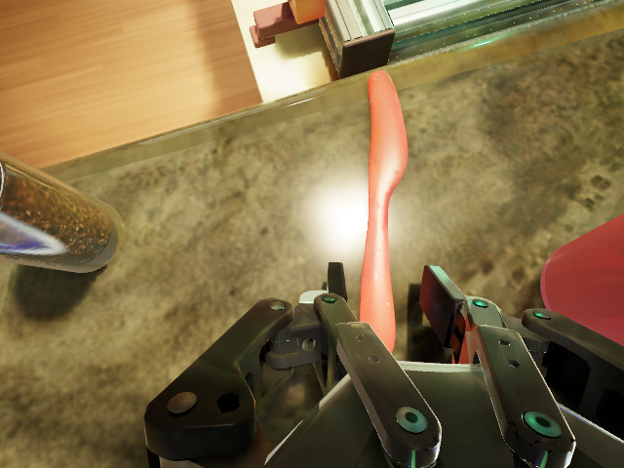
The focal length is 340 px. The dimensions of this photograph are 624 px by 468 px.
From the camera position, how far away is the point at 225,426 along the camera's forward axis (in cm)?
6.8

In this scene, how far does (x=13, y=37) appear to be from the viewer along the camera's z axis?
1.336 m

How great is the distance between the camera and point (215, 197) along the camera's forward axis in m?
0.199

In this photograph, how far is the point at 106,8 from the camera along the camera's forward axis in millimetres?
1355

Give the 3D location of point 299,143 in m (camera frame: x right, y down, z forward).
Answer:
(-0.007, -0.055, 0.205)

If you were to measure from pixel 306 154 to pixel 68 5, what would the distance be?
1757 millimetres

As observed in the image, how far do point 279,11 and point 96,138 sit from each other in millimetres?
1247

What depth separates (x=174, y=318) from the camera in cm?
18.5

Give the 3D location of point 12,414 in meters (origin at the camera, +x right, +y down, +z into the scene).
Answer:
(-0.157, 0.095, 0.176)

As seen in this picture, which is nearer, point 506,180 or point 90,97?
point 506,180

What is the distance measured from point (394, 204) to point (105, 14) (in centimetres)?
168.8

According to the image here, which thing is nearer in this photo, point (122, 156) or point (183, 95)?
point (122, 156)

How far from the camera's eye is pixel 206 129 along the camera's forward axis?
0.688 feet

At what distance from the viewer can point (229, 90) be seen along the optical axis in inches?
49.53

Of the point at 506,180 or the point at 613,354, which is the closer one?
the point at 613,354

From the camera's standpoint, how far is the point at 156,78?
127.8 cm

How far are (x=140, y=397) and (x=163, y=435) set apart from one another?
13.2 centimetres
